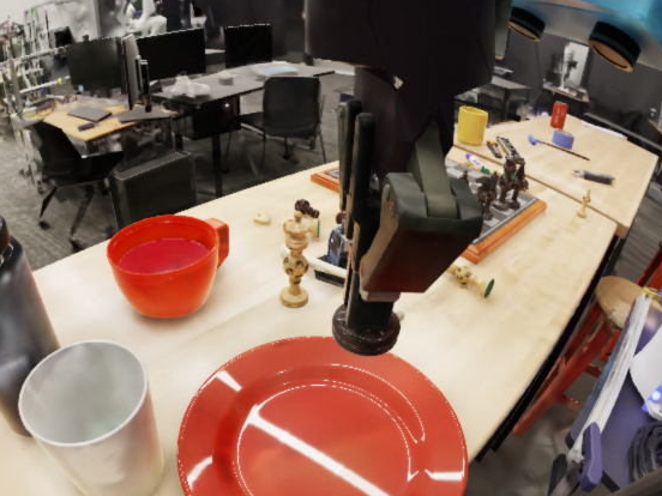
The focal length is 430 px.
The red cup @ x=145, y=291 — depth? ~439 mm
Along the viewing direction, how far away is the spot at pixel x=217, y=301? ~524 mm
The red plate @ x=293, y=460 is how far from the camera? ~342 mm
Less than 200 mm between the lens and the white cup @ x=73, y=401? Return a boolean. False
